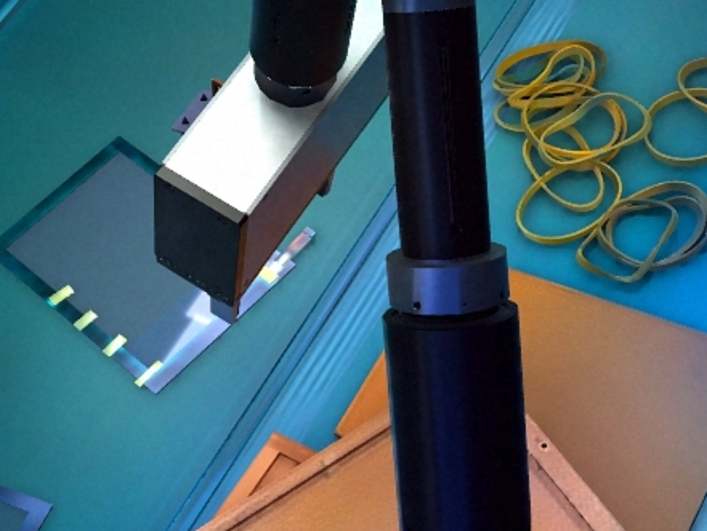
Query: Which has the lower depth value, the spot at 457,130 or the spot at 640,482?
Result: The spot at 457,130.
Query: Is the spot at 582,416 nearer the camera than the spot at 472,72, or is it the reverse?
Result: The spot at 472,72.
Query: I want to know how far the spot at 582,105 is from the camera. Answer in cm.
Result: 124.4cm.
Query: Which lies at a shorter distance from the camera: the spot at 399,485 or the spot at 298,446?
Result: The spot at 399,485.
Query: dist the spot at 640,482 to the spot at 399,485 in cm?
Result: 45.4cm.
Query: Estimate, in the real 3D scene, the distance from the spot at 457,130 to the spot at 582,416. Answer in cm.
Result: 53.0cm.
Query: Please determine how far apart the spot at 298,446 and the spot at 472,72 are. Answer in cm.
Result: 52.8cm.
